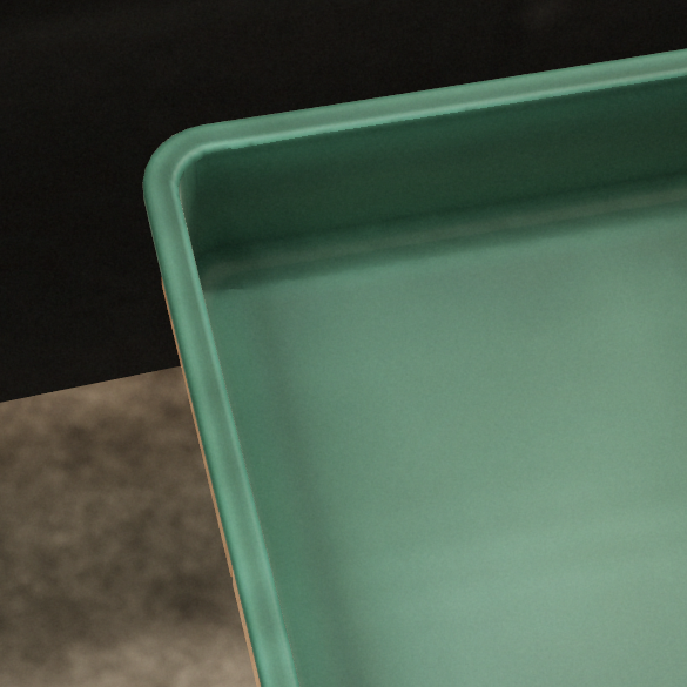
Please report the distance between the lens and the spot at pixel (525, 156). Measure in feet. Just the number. 5.0
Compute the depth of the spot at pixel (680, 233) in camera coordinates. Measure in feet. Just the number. 5.1
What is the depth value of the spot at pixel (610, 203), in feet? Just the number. 5.1
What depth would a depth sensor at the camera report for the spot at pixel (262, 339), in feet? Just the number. 5.0
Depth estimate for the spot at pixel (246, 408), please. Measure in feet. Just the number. 5.0
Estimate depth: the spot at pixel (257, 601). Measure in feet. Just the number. 4.5
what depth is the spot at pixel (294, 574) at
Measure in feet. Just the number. 4.8
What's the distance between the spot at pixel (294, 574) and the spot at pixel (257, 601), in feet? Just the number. 0.3
